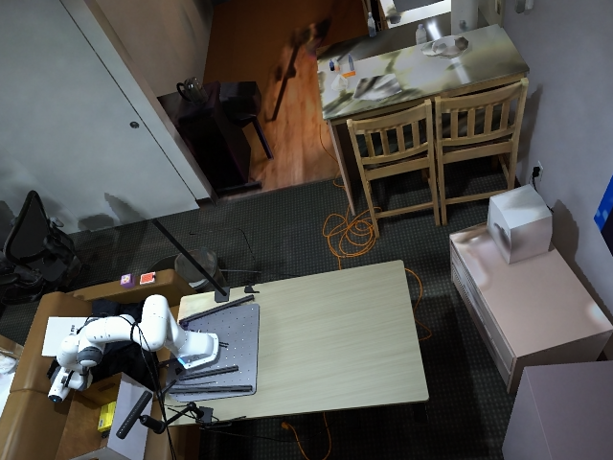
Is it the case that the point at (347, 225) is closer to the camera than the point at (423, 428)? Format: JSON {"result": false}
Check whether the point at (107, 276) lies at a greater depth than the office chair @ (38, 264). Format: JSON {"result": true}
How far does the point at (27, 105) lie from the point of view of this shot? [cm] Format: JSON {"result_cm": 312}
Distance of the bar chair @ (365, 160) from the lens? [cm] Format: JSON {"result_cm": 277}
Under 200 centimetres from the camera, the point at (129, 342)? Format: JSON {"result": false}
